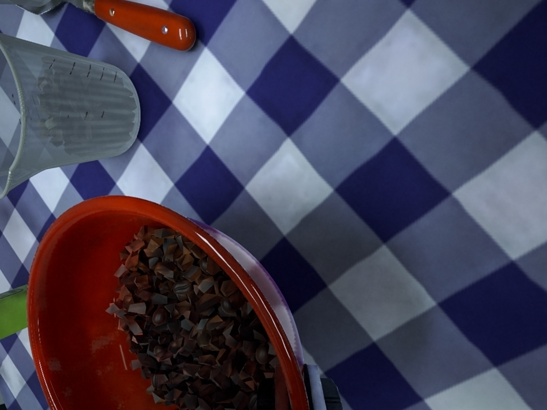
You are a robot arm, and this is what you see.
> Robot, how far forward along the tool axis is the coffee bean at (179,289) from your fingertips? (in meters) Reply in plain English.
Along the tool axis, the coffee bean at (179,289) sits beyond the tool tip by 0.031 meters.
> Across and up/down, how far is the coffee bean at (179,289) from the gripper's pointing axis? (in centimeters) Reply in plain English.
To line the gripper up with the coffee bean at (179,289) in its own frame, it should move 5.7 centimeters to the left and 3.0 centimeters up.
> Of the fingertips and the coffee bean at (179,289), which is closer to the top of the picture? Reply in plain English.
The coffee bean at (179,289) is nearer the top of the picture than the fingertips.
